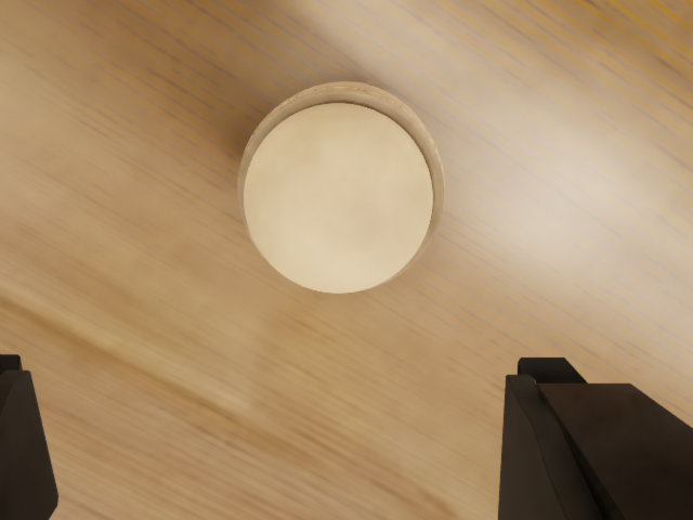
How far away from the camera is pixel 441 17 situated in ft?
0.59

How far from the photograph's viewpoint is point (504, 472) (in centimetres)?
6.8

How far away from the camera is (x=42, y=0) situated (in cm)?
18.2

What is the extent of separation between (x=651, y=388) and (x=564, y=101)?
0.10 meters

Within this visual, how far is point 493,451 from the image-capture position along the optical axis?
228 millimetres

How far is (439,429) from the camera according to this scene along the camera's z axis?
0.23 m

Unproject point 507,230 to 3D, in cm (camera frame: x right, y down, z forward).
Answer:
(5.1, -0.9, 19.9)

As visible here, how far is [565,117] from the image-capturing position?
187 millimetres

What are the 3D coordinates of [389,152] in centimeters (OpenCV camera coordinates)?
(0.8, -2.1, 12.2)

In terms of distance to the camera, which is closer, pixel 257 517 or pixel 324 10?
pixel 324 10

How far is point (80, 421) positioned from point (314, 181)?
0.539 ft

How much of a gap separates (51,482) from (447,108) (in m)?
0.15

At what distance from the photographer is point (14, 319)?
0.717 feet

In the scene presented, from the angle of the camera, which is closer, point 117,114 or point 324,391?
point 117,114

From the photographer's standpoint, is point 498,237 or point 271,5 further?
point 498,237

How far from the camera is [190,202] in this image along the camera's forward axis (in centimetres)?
20.1

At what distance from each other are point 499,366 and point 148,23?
15.6 cm
